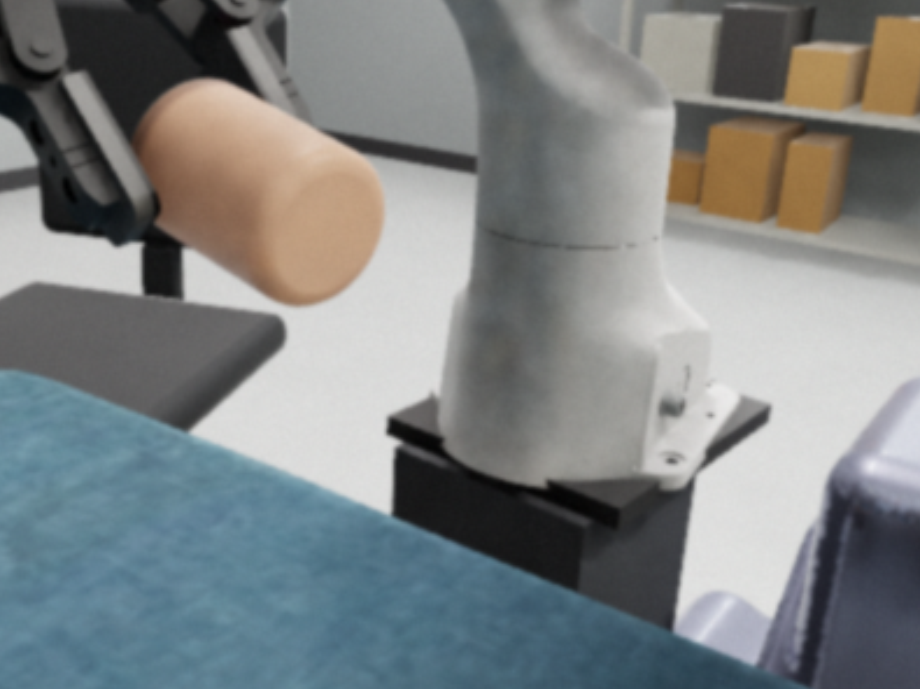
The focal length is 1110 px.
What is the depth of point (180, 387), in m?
1.417
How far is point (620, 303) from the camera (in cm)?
62.2
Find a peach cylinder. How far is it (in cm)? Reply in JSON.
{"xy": [250, 152], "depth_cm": 23.8}
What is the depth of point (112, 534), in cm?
58.1
